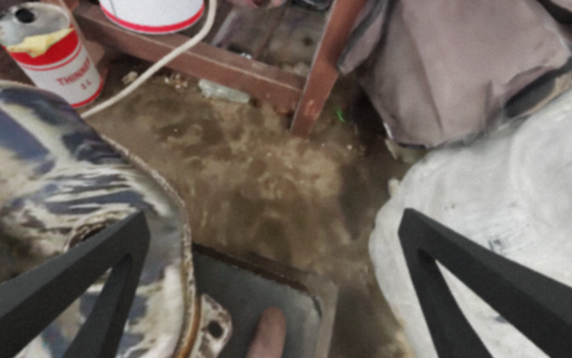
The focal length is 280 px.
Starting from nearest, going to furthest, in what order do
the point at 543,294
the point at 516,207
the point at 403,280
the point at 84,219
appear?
the point at 543,294
the point at 84,219
the point at 516,207
the point at 403,280

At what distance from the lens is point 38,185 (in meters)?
0.233

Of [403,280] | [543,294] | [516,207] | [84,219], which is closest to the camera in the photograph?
[543,294]

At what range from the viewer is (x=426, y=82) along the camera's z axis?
339 millimetres

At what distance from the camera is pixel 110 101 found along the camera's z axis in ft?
1.239

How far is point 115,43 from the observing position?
1.730 ft

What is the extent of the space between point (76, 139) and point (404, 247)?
1.061ft

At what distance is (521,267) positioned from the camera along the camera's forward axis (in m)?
0.073

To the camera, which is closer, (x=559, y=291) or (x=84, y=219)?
(x=559, y=291)

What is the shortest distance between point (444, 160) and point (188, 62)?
49.4cm

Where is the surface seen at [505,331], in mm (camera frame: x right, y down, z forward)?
(262, 174, 374)

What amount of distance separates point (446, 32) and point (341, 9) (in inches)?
5.36

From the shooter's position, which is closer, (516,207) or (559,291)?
(559,291)

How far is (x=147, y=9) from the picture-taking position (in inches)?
17.75

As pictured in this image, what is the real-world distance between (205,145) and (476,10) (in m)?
0.511

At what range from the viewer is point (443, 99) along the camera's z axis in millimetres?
351

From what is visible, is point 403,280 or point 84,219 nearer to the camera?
point 84,219

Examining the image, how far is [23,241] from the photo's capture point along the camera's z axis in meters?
0.225

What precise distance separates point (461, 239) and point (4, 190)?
12.02 inches

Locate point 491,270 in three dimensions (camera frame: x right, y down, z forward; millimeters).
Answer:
(49, 20, 72)

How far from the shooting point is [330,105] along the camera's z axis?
716 mm

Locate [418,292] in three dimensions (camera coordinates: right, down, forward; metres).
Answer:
(0.046, 0.038, 0.107)

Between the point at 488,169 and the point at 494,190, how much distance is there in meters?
0.038
